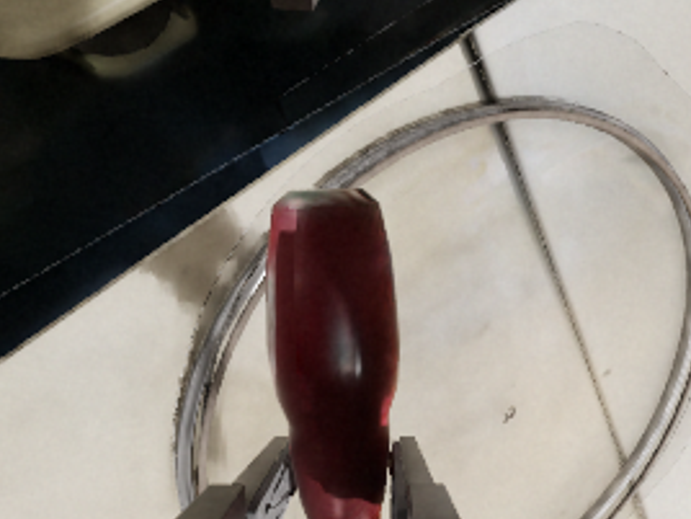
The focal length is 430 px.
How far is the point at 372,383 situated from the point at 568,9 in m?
0.240

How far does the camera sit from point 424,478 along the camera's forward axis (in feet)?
0.295

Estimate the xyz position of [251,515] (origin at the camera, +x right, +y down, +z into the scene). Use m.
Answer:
(-0.018, 0.050, 0.080)

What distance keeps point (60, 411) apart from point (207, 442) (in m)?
0.066

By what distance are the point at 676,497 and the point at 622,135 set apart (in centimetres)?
41.7

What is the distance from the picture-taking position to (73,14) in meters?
0.464

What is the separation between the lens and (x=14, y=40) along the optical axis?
0.456 metres

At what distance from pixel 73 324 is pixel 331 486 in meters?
0.154

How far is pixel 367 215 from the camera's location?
0.087m

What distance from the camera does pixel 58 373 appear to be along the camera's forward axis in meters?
0.199

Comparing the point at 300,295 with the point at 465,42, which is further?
the point at 465,42

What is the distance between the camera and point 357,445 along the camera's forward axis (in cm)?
9.3

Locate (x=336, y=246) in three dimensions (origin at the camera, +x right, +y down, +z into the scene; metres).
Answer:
(-0.001, -0.002, 0.084)

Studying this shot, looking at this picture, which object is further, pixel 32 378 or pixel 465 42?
pixel 465 42

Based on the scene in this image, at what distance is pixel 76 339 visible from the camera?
0.198m

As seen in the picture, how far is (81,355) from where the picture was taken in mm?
200

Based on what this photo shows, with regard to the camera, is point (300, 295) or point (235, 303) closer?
point (300, 295)
